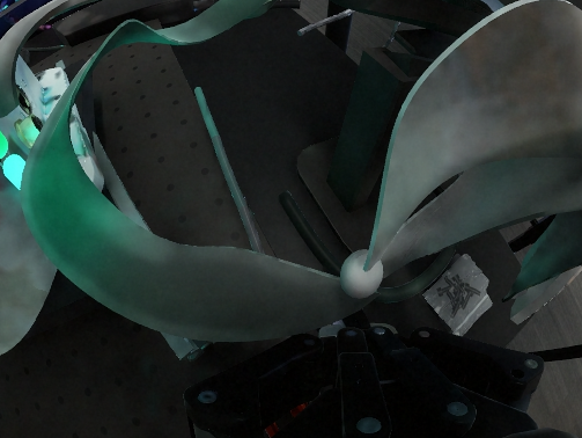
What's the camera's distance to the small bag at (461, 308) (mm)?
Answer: It's 162 mm away.
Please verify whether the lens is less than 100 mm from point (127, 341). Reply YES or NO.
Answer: NO
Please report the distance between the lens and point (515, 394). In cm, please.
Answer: Point (515, 394) sits about 7 cm away.
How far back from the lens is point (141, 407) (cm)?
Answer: Looks like 13 cm.
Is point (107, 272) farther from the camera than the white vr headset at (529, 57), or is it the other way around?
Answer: Probably point (107, 272).
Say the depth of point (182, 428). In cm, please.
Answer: 13 cm or so.
